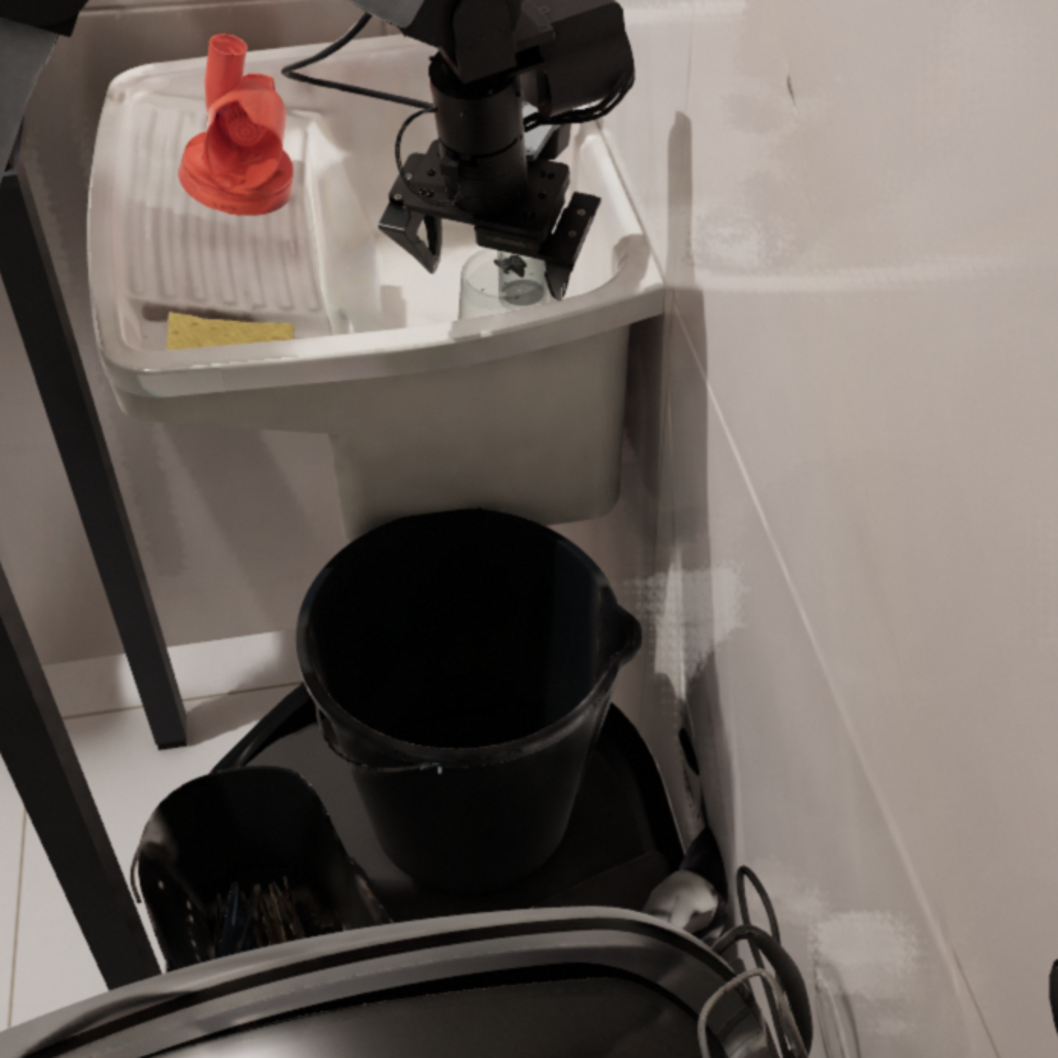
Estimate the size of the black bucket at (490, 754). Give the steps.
Actual span ≈ 30.7 cm
Opposite edges: (380, 845), (517, 515)
Span in the image = √((517 − 380)² + (845 − 515)²) = 357 px
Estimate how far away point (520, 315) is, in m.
1.082
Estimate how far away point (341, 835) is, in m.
1.296
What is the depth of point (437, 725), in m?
1.368
